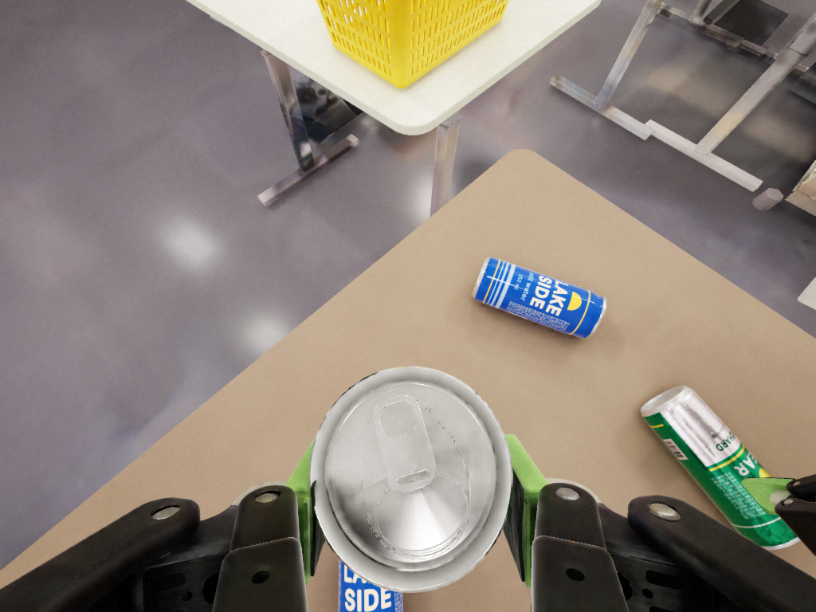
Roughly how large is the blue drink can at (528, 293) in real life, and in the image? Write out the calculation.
Physical span: about 13.3 cm
Opposite edges: (479, 276), (600, 320)
Apparent span = sqrt((600 - 479)^2 + (320 - 276)^2) = 129 px
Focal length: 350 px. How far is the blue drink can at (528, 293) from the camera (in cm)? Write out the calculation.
Distance from the camera = focal length * physical span / apparent span = 350 * 13.3 / 129 = 36.1 cm
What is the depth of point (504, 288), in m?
0.383
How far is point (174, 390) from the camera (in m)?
1.275
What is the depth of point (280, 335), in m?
1.354
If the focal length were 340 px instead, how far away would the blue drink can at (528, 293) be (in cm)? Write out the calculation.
Distance from the camera = focal length * physical span / apparent span = 340 * 13.3 / 129 = 35.1 cm
